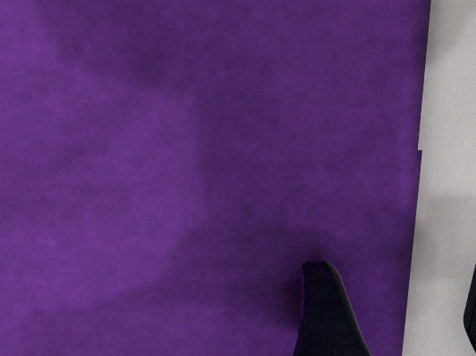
The end effector points straight at the point at 242,83 after shifting 3.6 centimetres to the left and 4.8 centimetres up.
The axial distance from the jaws to the point at 242,83 is 0.5 centimetres.
The point at 386,219 sits 1.6 centimetres from the gripper's fingertips.
